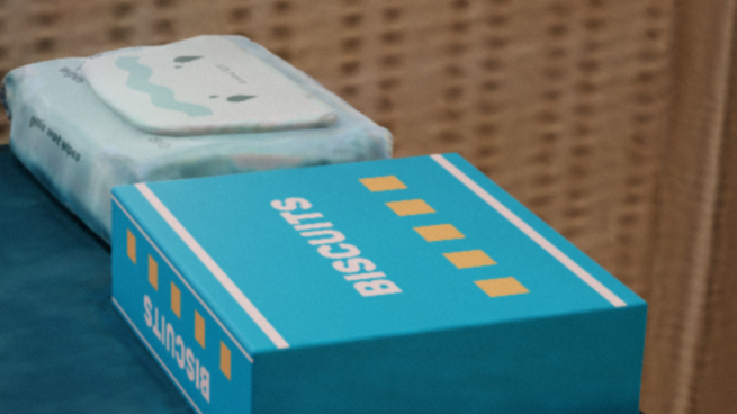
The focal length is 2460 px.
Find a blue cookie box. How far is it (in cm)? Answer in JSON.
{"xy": [347, 344], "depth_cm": 77.5}
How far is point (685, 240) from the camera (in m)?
1.37
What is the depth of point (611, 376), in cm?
81.5
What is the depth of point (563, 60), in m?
1.29
